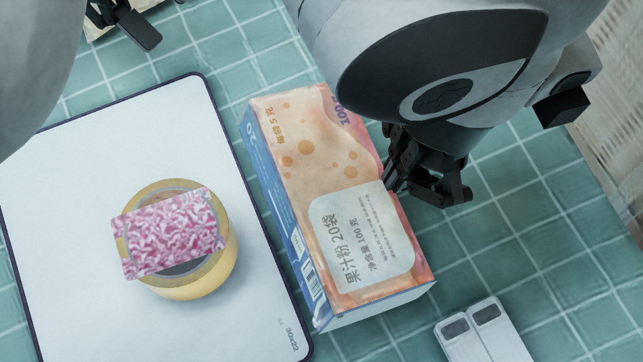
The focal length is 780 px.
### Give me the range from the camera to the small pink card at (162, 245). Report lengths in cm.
64 cm

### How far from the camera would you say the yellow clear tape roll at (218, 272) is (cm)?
65 cm

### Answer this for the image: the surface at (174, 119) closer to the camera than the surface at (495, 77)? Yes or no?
No

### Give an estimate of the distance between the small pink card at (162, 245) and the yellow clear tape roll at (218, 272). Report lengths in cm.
5 cm

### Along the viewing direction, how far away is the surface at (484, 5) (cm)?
36 cm

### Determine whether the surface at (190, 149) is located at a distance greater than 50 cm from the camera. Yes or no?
Yes

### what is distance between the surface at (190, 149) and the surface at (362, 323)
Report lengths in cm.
23 cm

